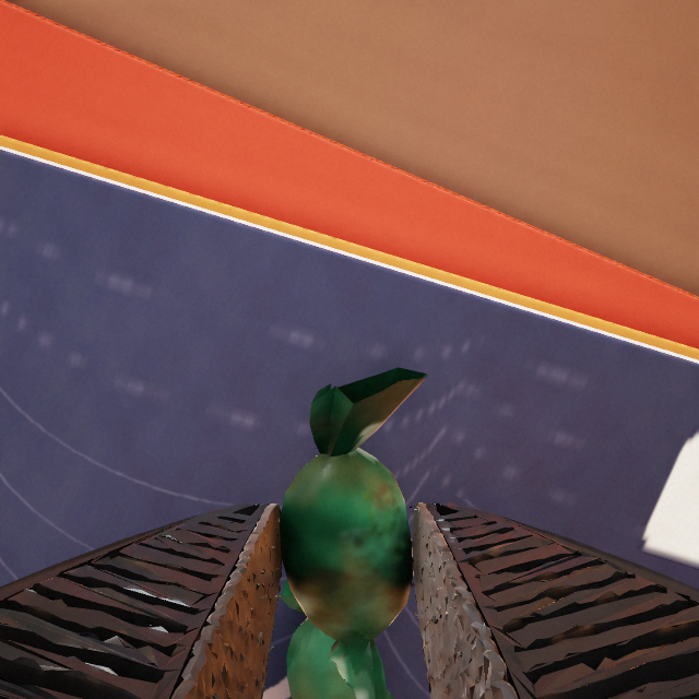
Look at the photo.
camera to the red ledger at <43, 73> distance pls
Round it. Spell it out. sixteen centimetres
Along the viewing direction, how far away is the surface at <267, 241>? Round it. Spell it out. fourteen centimetres
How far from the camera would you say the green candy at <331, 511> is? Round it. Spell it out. nine centimetres
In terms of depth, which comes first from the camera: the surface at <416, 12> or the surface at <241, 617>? the surface at <241, 617>
